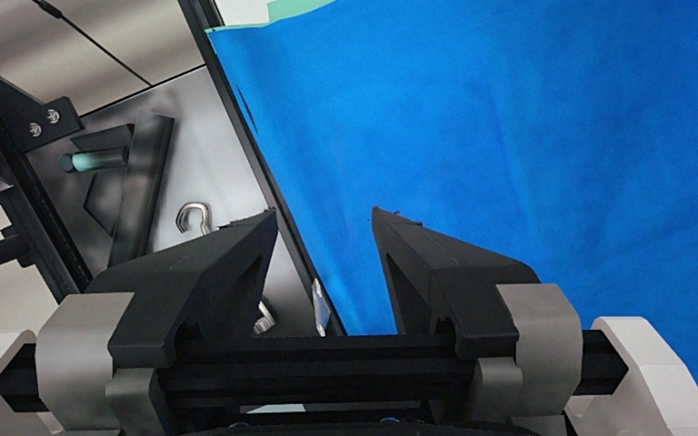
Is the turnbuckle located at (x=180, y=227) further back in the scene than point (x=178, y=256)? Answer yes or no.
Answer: yes
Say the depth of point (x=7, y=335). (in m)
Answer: around 0.082 m
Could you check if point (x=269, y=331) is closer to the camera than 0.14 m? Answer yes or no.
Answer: no
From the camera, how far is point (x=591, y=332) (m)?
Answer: around 0.088 m
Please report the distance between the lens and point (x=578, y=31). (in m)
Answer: around 0.269 m
